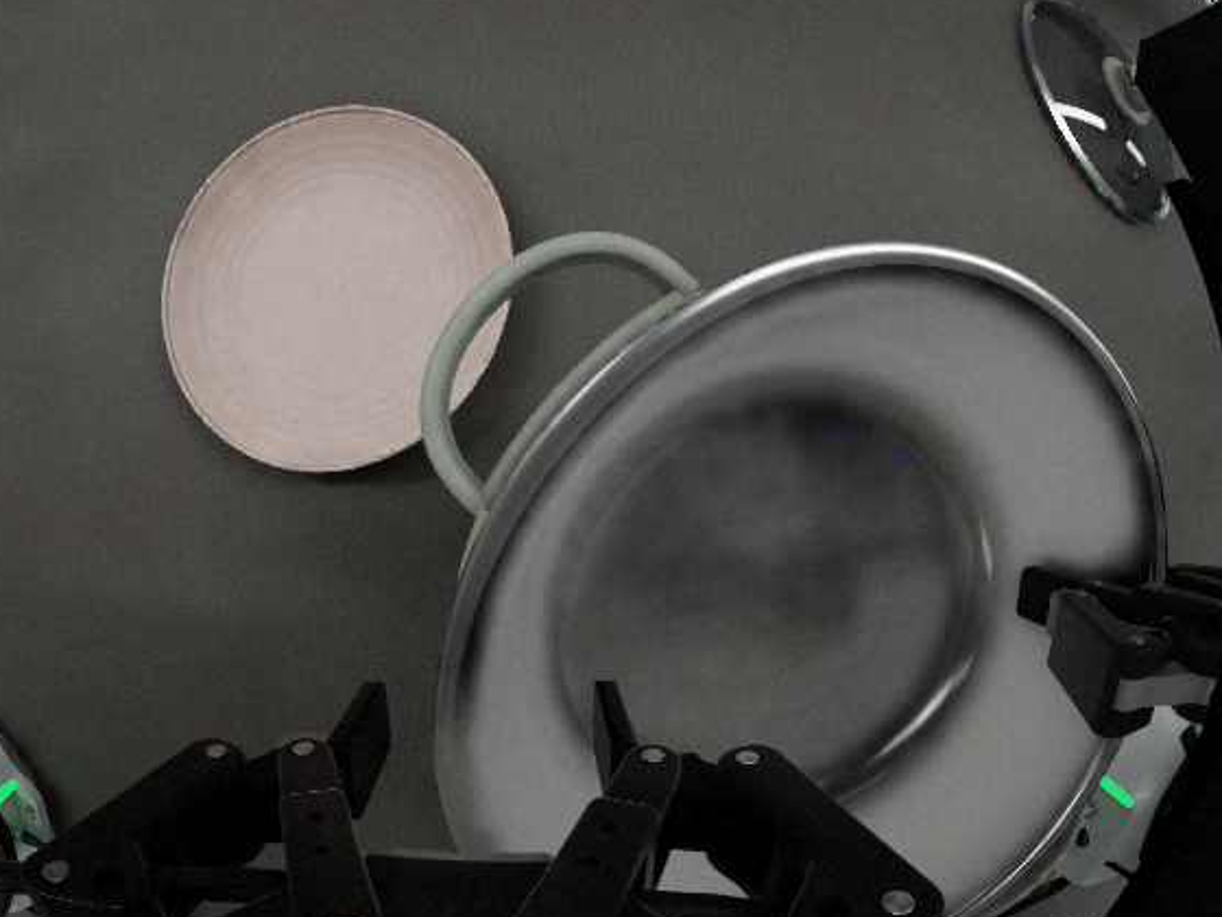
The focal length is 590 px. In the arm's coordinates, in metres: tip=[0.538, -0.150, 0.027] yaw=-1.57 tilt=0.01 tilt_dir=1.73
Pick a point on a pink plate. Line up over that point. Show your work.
Pink plate: pixel (328, 265)
Spot straight below the gripper: (495, 678)
Offset right in the image ≈ -0.101 m
Offset up in the image ≈ 0.169 m
Image right, in the arm's axes = (cos(yaw), sin(yaw)) = (cos(-1.57), sin(-1.57)) = (0.001, -1.000)
Image up, in the arm's axes = (-sin(yaw), cos(yaw)) = (1.000, 0.001)
Move = offset right · image right + offset up · image up = -0.101 · (0.001, -1.000) + 0.169 · (1.000, 0.001) = (0.169, 0.101) m
New position = tip + move = (0.538, -0.150) + (0.169, 0.101) = (0.707, -0.049) m
Distance to move = √(0.169² + 0.101²) = 0.197 m
Lined up already (within 0.02 m)? 0.197 ≥ 0.02, so no
